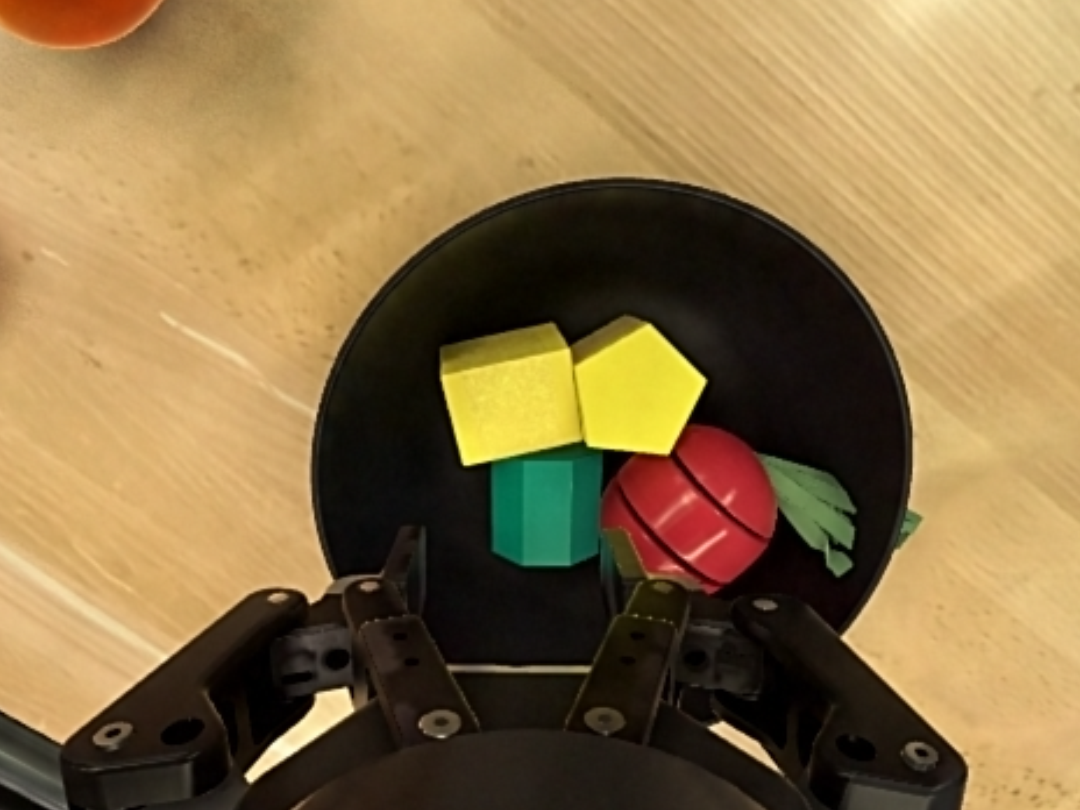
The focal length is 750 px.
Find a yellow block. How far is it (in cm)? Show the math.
Position in the image: (494, 389)
Edges: (447, 407), (574, 380)
Span in the image = sqrt((574 - 447)^2 + (407 - 380)^2) = 130 px
Physical span: about 3.9 cm
Distance from the camera = focal length * physical span / span in the image = 750 * 3.9 / 130 = 22.5 cm
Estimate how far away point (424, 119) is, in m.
0.243
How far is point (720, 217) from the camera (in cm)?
20.0
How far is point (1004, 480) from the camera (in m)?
0.280
